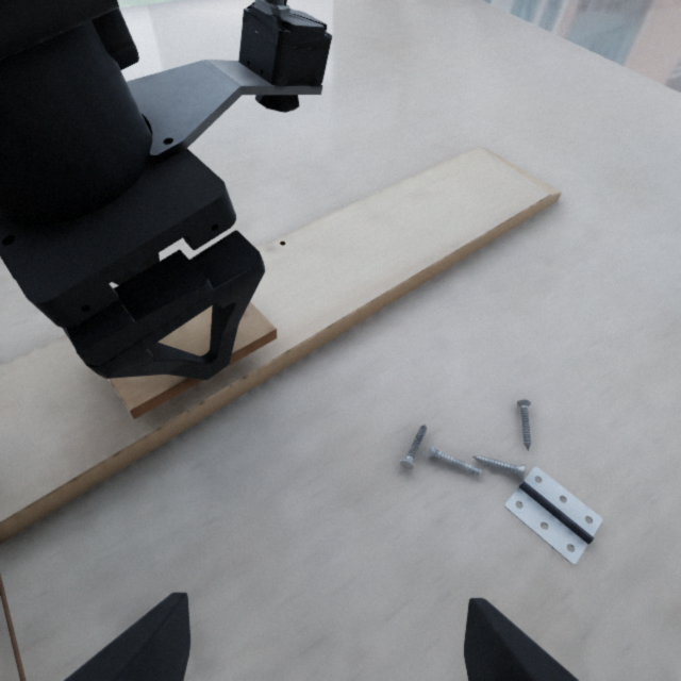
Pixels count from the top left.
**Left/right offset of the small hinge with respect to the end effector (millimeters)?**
114 to the right

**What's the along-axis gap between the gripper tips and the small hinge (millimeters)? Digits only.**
119

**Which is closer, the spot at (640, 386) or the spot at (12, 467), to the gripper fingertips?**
spot at (12, 467)

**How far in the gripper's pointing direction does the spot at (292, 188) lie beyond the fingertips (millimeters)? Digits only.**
327

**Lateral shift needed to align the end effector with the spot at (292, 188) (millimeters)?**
34 to the left

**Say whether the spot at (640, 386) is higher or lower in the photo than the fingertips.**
higher

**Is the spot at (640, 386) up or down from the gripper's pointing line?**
down

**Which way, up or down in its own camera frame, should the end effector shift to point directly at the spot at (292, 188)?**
up

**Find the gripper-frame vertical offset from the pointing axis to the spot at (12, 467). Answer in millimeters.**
30 down

